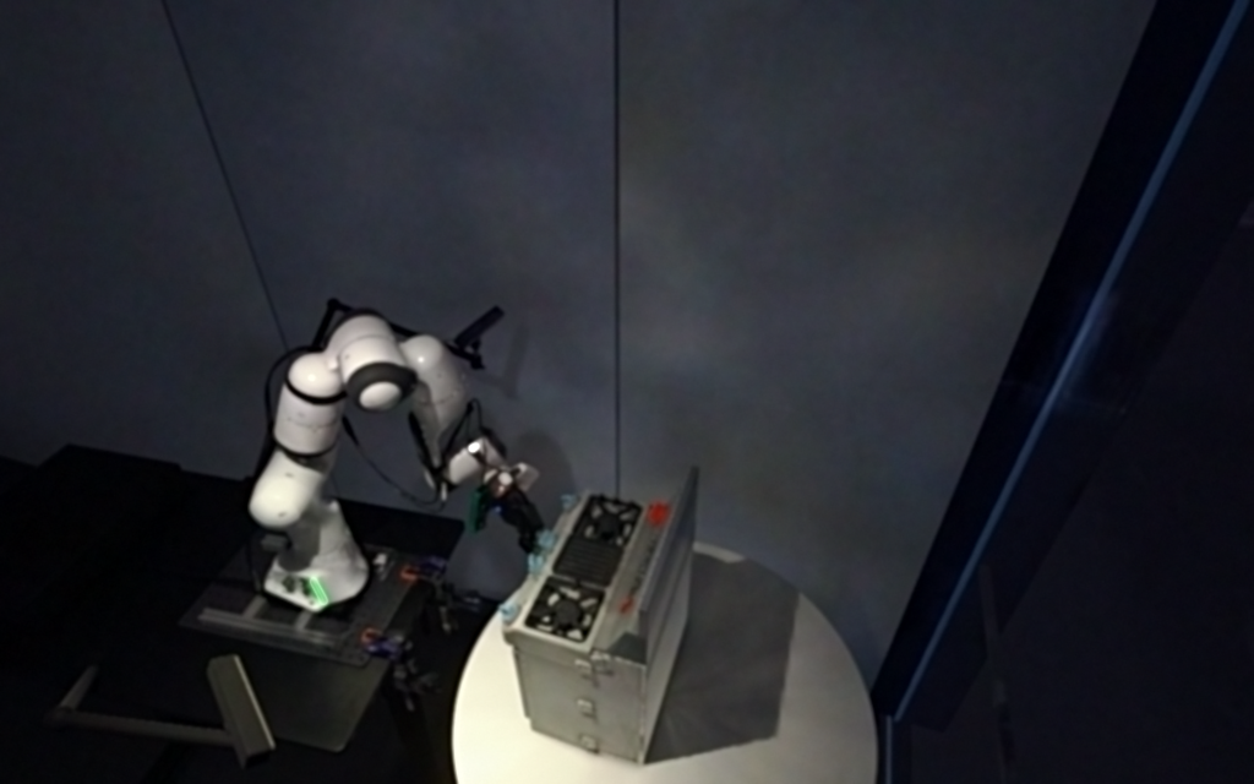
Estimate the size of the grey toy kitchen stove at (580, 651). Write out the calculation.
True size ≈ 51.4 cm
Edge pixels: (554, 738), (627, 498)
Size in pixels = √((627 - 554)² + (738 - 498)²) = 251 px
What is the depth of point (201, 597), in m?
1.61
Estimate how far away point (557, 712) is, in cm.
138.8
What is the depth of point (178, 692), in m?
1.44
